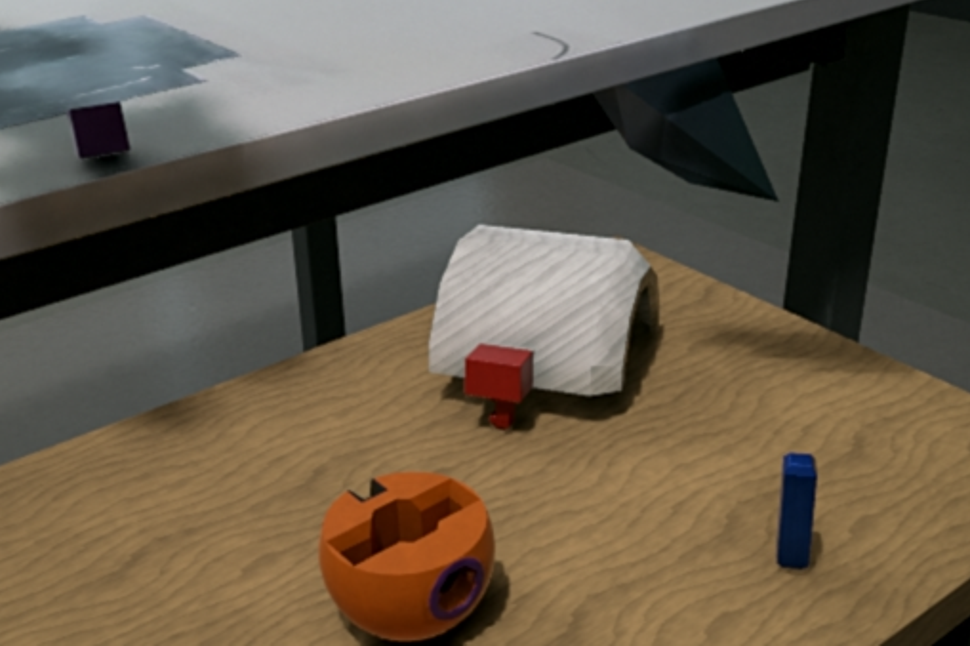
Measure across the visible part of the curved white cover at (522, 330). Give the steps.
Physical span ≈ 6.9 cm
Edge pixels: (432, 321), (628, 341)
Span in the image = √((628 − 432)² + (341 − 321)²) = 197 px
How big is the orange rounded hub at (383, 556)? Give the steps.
Physical span ≈ 4.7 cm
Edge pixels: (318, 556), (495, 556)
Span in the image = 495 − 318 = 177 px
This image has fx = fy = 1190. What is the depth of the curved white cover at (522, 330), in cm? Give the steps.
Depth = focal length × physical span / span in the image = 1190 × 6.9 / 197 = 41.7 cm
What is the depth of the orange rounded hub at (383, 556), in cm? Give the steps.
Depth = focal length × physical span / span in the image = 1190 × 4.7 / 177 = 31.6 cm
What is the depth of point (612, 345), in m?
0.41
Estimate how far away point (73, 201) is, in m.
0.39
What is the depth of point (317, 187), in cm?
49.5
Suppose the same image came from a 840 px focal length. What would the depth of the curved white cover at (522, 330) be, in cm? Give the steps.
Depth = focal length × physical span / span in the image = 840 × 6.9 / 197 = 29.4 cm
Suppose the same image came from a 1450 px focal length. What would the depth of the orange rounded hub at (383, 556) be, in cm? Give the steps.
Depth = focal length × physical span / span in the image = 1450 × 4.7 / 177 = 38.5 cm
